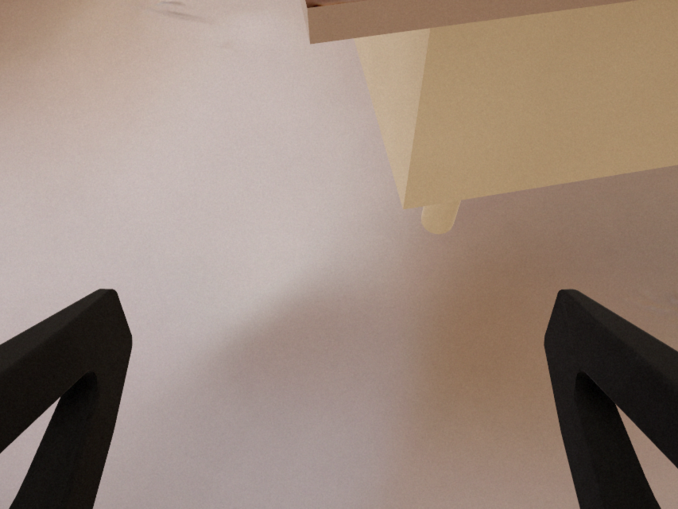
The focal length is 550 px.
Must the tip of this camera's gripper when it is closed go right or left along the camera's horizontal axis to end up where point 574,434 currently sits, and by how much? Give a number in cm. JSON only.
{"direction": "right", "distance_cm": 4.0}

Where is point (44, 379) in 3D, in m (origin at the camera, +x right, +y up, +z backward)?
(-0.041, -0.017, -0.077)

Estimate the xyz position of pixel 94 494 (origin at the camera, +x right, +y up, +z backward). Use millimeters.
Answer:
(-41, -40, -93)

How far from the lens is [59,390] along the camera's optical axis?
0.081 m

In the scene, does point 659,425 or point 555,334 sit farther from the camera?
point 555,334

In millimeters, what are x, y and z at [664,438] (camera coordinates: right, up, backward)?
(40, -23, -67)

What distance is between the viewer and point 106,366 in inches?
3.77

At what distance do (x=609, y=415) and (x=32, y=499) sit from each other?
9.1cm

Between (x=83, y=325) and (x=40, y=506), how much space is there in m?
0.027

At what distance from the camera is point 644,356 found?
71 millimetres

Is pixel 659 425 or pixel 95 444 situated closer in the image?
pixel 659 425

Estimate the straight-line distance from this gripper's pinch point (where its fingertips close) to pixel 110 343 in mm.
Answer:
41

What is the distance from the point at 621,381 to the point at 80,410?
0.084 metres

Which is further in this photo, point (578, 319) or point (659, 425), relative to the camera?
point (578, 319)

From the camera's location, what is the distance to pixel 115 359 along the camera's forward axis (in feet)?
0.326

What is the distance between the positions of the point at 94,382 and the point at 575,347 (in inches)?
3.18

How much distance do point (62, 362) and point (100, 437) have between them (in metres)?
0.020

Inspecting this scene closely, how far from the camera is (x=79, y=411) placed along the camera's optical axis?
0.091m

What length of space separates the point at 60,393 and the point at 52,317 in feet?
0.039

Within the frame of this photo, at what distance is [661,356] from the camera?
0.234ft

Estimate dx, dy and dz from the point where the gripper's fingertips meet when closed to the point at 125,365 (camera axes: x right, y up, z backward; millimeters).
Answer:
(-40, -10, -1)

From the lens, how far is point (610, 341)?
0.079 meters

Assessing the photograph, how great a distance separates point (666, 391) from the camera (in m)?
0.066

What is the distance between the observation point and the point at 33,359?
2.94 inches
